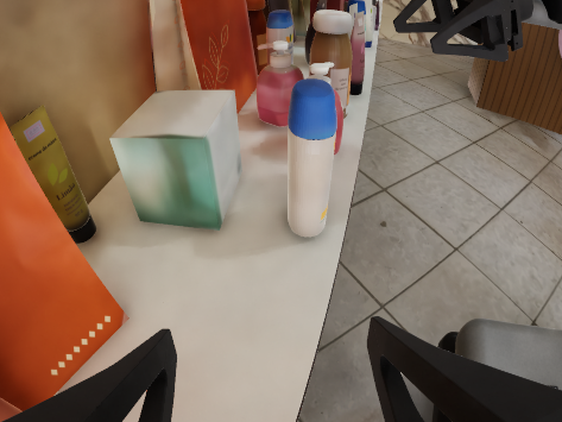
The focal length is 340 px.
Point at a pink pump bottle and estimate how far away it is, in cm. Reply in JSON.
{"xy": [281, 86], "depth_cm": 40.9}
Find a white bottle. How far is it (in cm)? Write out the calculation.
Location: (302, 187)
Endpoints: (287, 157), (333, 157)
Size in the image = 333 - 287 = 46 px
Real size: about 3.6 cm
Distance = focal length * real size / size in the image = 340 * 3.6 / 46 = 26.6 cm
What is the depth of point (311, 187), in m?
0.267
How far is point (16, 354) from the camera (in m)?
0.174
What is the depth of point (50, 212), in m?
0.182
